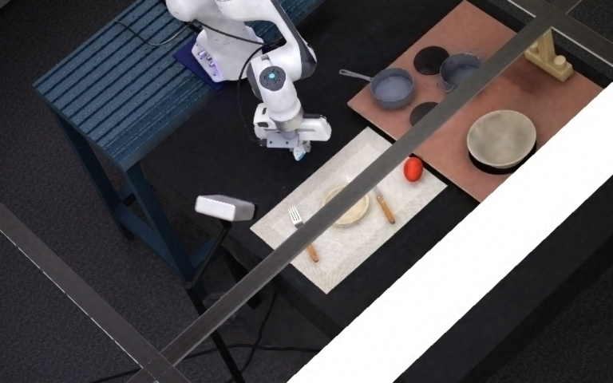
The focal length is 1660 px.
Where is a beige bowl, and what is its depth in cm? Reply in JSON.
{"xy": [508, 131], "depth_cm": 435.6}
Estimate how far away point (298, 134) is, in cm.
432.7
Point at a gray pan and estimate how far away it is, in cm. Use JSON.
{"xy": [397, 84], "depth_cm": 451.3}
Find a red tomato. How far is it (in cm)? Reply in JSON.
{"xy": [416, 163], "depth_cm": 433.8}
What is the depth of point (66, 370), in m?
5.280
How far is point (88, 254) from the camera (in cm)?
552.7
